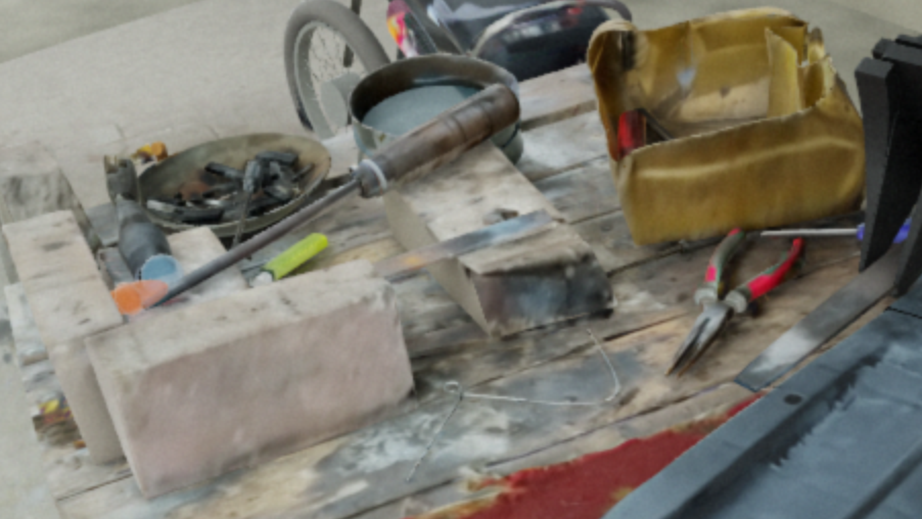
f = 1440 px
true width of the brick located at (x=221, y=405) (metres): 0.114
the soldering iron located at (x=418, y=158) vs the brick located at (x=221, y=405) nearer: brick
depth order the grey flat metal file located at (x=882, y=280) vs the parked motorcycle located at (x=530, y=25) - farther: parked motorcycle
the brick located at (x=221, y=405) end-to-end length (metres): 0.199
